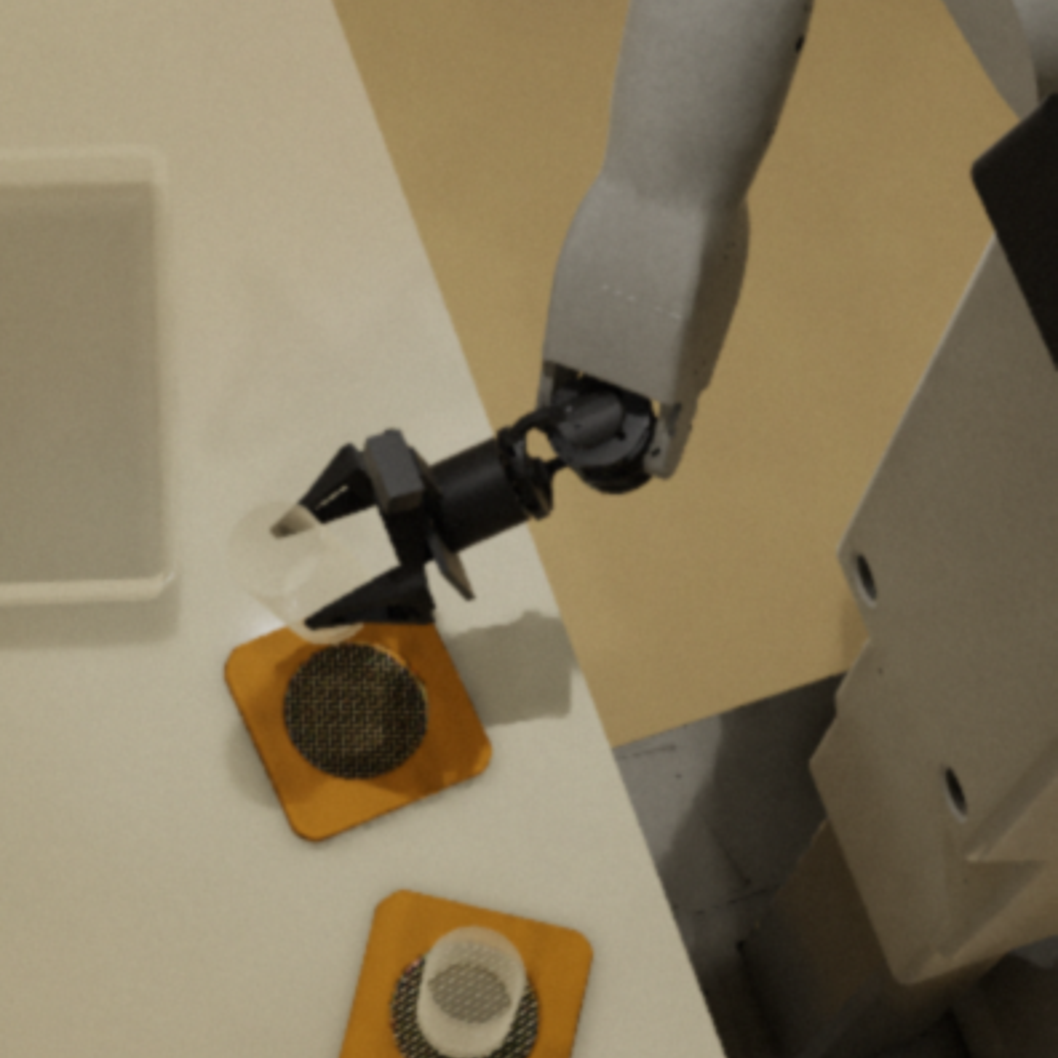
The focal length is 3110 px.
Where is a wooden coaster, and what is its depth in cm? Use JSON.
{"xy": [345, 741], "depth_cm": 208.4}
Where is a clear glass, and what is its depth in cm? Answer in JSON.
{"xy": [281, 565], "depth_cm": 200.5}
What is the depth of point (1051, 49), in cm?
136.6
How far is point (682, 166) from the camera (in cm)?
181.7
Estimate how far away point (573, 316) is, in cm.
187.6
